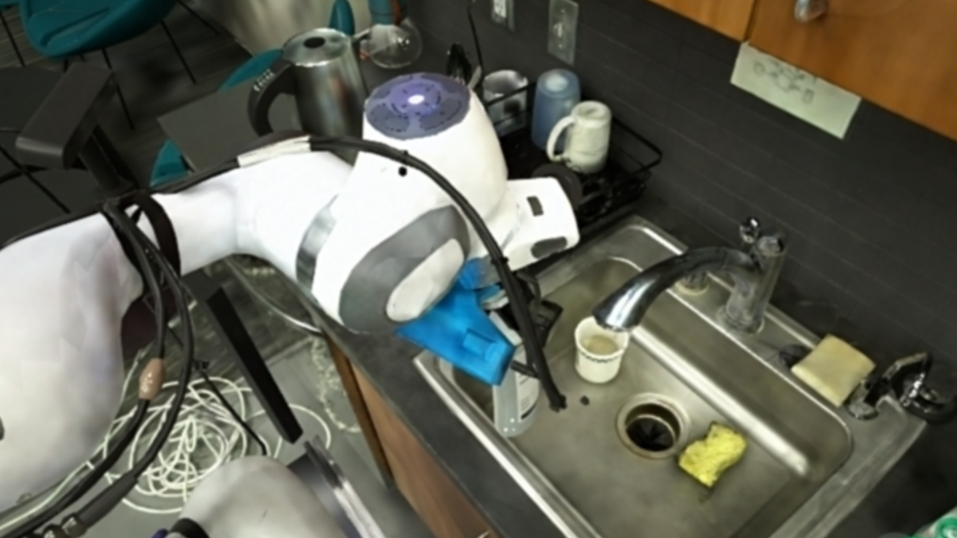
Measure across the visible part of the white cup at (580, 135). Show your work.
Real size ≈ 10.0 cm
Edges: (551, 132), (608, 139)
Apparent size = √((608 − 551)² + (139 − 132)²) = 57 px
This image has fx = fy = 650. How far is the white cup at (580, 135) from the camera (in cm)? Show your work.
Depth = focal length × real size ÷ apparent size = 650 × 10.0 ÷ 57 = 114.0 cm
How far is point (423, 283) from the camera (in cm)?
44.4
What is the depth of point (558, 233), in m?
0.529
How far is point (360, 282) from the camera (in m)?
0.417
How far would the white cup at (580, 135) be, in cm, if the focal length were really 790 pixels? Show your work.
Depth = focal length × real size ÷ apparent size = 790 × 10.0 ÷ 57 = 138.6 cm
